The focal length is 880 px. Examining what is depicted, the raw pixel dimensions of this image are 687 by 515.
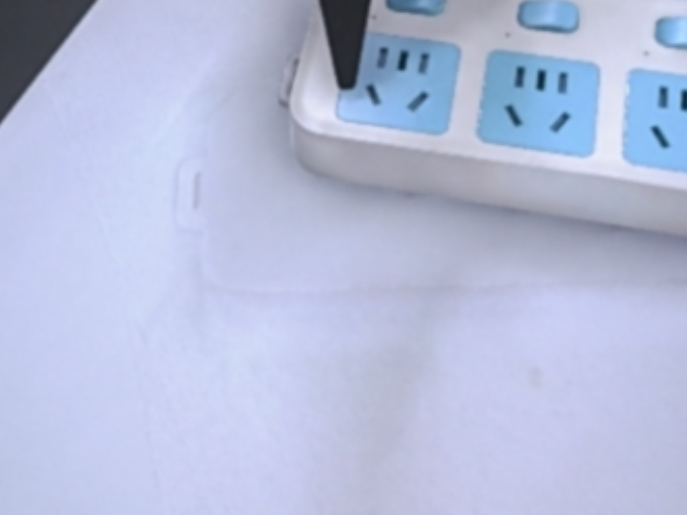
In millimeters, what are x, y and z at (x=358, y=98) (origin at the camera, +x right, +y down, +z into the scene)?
(4, -48, 262)

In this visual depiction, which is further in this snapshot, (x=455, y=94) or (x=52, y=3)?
(x=52, y=3)

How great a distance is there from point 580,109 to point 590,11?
3.7cm

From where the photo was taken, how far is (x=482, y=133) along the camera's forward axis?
0.842 feet

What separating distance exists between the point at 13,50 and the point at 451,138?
0.400 metres

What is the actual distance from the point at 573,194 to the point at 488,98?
0.038m

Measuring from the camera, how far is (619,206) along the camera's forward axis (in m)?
0.264

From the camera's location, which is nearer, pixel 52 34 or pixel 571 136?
pixel 571 136

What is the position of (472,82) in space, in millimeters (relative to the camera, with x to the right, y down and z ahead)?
(39, -53, 265)

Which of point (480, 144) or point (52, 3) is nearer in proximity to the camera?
point (480, 144)

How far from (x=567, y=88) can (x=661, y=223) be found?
0.049 m

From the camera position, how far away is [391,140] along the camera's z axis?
0.845ft

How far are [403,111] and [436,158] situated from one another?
0.017 m

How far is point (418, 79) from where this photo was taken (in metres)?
0.265

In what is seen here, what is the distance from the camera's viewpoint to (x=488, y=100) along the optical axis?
0.261 m

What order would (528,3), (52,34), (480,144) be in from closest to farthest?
(480,144)
(528,3)
(52,34)

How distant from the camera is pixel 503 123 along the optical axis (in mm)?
258

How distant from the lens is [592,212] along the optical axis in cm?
26.9

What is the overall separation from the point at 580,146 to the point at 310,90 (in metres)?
0.081

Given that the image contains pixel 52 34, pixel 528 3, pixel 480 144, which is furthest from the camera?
pixel 52 34

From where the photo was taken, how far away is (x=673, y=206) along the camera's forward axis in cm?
25.8

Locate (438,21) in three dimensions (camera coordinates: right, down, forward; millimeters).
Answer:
(30, -74, 274)

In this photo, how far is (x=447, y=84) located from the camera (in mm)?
264
